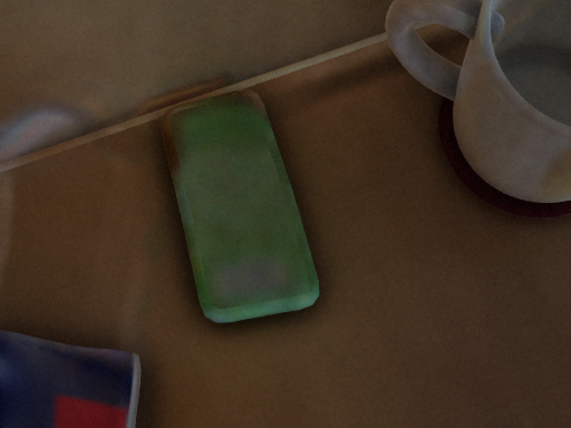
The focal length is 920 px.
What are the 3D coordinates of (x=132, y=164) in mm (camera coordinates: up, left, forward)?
(21, 66, 399)

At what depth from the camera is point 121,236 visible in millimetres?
387

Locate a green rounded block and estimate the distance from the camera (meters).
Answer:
(270, 251), 0.376 meters

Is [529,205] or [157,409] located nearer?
[157,409]

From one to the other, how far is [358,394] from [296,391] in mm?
25

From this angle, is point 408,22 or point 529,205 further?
point 529,205

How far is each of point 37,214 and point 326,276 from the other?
124mm

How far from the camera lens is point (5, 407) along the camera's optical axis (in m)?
0.342

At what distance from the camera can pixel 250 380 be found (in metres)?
0.370

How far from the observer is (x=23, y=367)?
34.4cm

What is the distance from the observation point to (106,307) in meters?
0.377

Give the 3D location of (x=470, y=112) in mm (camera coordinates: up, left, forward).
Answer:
(40, -73, 363)

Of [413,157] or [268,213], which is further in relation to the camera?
[413,157]

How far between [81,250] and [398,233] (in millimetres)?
133

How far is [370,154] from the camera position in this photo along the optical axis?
0.406 m

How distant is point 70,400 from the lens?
0.342 meters

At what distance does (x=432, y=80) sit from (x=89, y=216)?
15.5 centimetres

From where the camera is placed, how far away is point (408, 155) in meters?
0.407
